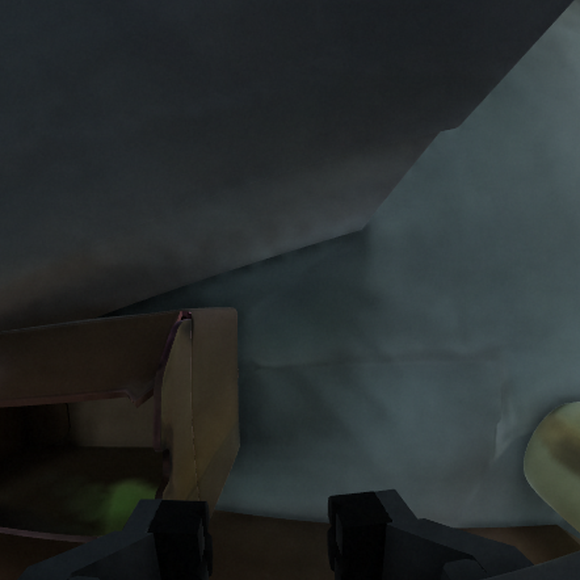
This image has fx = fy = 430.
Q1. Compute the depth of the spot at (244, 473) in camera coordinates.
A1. 31.9 cm

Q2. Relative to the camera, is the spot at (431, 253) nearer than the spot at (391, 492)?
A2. no

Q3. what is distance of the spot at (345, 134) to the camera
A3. 8.7 cm

